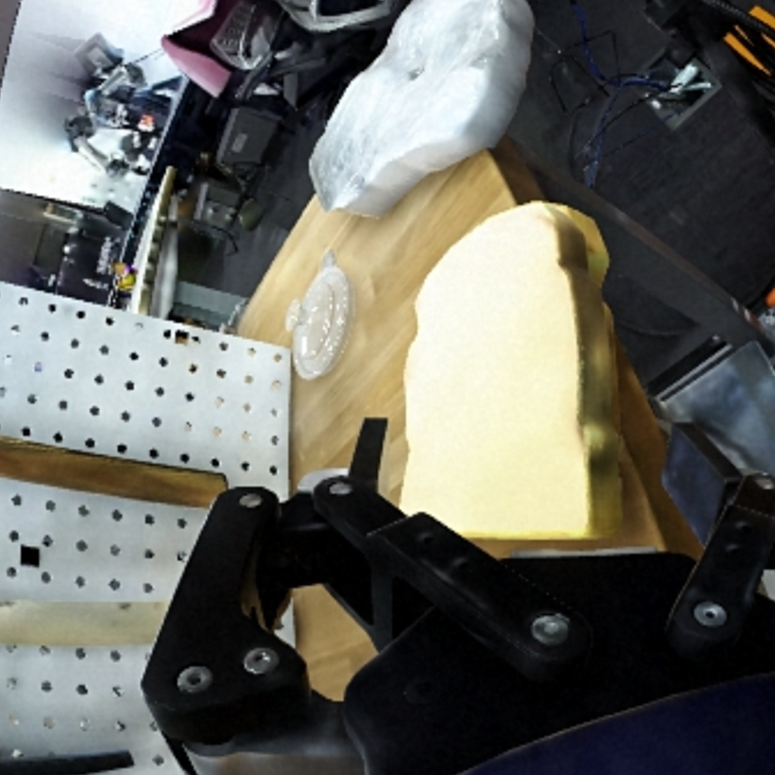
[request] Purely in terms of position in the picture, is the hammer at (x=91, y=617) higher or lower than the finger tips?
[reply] lower
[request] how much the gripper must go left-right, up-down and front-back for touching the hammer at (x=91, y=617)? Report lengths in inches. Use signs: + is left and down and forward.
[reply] [+9.2, +5.8, +1.5]
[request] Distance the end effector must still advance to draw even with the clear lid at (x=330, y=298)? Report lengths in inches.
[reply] 9.7
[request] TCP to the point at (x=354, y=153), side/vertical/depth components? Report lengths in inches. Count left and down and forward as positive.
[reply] [+3.6, -3.9, +10.3]
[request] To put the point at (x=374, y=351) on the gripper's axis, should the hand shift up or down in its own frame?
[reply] down
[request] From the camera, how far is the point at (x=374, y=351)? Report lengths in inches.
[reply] 14.6
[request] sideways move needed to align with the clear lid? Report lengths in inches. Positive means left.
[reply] +4.3
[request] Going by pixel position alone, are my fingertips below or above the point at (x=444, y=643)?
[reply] above
